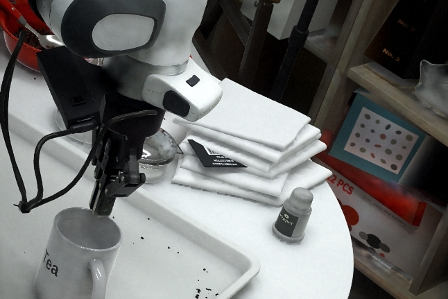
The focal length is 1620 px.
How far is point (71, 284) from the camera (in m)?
1.846
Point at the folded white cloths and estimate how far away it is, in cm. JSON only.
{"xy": [247, 121], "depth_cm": 224.4}
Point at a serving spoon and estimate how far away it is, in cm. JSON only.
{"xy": [12, 12], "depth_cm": 232.3}
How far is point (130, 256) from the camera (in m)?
2.005
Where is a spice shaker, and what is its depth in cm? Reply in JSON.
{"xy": [295, 223], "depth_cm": 214.2}
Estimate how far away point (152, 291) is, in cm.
195.8
